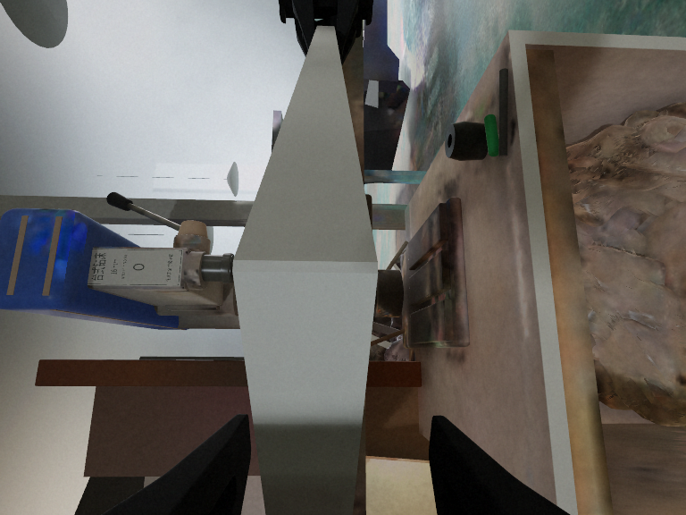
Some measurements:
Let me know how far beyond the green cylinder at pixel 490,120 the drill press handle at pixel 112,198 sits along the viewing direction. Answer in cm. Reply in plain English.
The gap is 26.1 centimeters.
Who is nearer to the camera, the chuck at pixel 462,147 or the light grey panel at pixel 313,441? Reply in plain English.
The light grey panel is nearer the lens.
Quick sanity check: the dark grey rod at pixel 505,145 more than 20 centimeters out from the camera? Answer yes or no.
Yes
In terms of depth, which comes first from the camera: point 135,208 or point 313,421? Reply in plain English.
Point 313,421 is closer to the camera.
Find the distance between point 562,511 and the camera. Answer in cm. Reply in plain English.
Approximately 6.3 centimeters.
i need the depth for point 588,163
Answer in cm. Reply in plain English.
60.2 centimeters from the camera.
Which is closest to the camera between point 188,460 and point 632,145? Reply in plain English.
Point 188,460 is closer to the camera.
